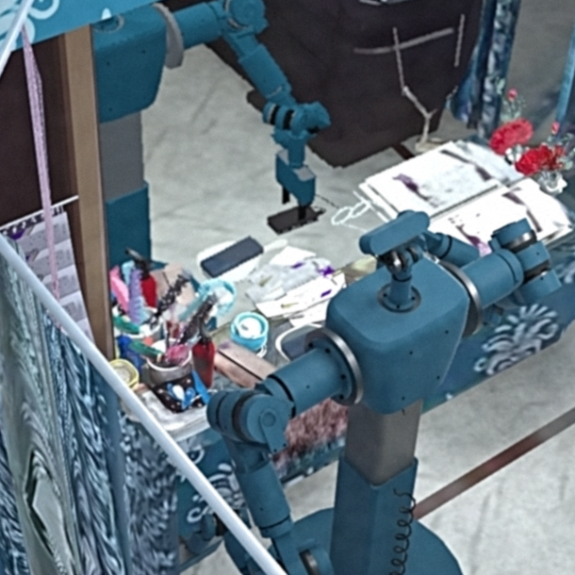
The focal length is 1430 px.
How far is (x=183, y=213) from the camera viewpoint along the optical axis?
332.7 centimetres

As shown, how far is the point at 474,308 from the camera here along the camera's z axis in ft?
10.003

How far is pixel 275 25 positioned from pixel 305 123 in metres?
0.328

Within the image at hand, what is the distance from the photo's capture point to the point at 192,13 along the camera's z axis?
296.2 centimetres

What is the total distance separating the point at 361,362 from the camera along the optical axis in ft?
9.557

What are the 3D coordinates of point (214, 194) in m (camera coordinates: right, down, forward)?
(-0.171, -0.218, 3.353)

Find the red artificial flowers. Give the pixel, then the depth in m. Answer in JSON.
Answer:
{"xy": [548, 153], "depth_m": 3.994}

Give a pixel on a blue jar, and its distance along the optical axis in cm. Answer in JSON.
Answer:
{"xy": [242, 328], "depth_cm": 363.2}

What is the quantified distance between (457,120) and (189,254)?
0.843 meters

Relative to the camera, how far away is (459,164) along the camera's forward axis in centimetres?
389.7

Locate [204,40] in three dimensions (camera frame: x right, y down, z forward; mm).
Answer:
(-177, -524, 3028)

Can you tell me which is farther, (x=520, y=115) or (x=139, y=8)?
(x=520, y=115)

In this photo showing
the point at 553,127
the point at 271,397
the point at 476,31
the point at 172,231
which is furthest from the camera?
the point at 553,127

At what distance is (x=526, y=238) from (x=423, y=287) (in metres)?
0.325

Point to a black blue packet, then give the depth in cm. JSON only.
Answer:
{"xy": [169, 392], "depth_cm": 344.1}

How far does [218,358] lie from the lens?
358.3 centimetres

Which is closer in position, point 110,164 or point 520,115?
point 110,164

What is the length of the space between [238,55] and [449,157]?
0.923 m

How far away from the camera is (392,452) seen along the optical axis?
10.593ft

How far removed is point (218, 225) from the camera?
3.431 m
